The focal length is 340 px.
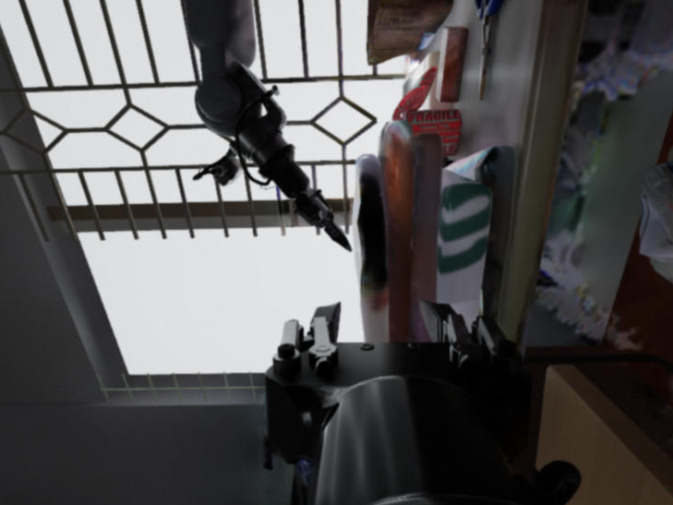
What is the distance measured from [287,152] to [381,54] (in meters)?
0.366

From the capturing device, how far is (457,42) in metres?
0.429

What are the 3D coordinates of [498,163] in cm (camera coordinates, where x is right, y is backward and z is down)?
(14.9, -29.4, -8.2)

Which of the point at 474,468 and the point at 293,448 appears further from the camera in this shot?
the point at 293,448

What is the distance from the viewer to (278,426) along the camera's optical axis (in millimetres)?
117

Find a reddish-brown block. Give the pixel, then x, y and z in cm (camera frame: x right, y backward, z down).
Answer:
[452, 49], at (15.9, -43.4, -27.7)

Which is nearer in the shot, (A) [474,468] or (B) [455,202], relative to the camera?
(A) [474,468]

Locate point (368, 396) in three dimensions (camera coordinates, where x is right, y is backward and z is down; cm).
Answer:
(0.9, -8.7, 3.6)

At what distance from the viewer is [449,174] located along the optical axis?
37.2cm

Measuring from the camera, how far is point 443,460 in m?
0.063

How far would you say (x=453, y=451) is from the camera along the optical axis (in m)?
0.065

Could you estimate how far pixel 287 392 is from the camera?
0.111m

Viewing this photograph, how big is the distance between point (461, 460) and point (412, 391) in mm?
22

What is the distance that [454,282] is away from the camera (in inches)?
13.07

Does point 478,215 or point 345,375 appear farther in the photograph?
point 478,215

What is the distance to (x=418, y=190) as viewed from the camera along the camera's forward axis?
0.307 m

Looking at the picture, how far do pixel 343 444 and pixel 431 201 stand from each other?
0.263m

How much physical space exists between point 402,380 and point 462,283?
0.871 feet
